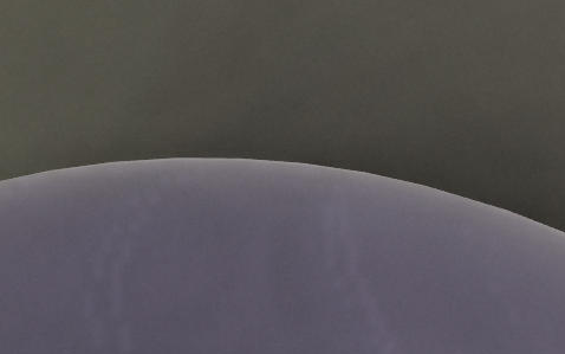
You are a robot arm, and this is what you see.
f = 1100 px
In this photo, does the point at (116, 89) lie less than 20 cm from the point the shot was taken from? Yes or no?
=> Yes
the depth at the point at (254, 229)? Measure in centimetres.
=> From where the picture was taken, the point at (254, 229) is about 5.5 cm away.
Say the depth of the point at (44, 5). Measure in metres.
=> Looking through the camera, the point at (44, 5) is about 0.122 m away.
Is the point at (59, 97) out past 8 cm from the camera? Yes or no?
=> Yes
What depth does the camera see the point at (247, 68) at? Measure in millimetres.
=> The point at (247, 68) is at a depth of 124 mm.
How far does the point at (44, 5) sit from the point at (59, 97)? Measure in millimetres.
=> The estimated distance from the point at (44, 5) to the point at (59, 97) is 10 mm.
